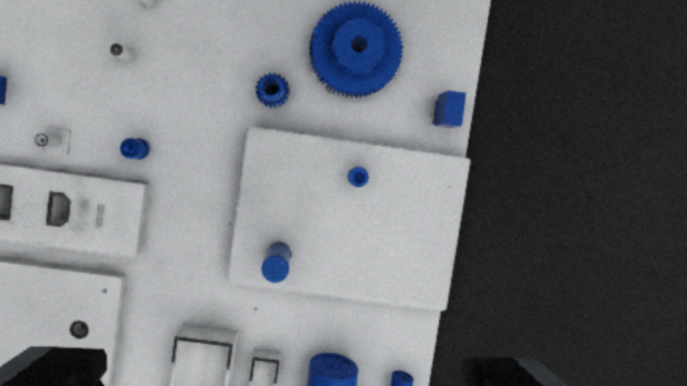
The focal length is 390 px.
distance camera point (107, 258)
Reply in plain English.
The camera is 25.8 cm from point (107, 258).
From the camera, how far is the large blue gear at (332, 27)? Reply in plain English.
Looks like 25.3 cm.
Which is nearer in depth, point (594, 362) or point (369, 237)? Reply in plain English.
It looks like point (369, 237) is nearer.
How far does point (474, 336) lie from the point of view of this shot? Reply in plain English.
Its depth is about 30.4 cm.
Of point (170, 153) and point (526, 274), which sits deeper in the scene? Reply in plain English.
Point (526, 274), it's more distant.
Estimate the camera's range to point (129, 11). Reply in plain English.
It's about 24.4 cm away.
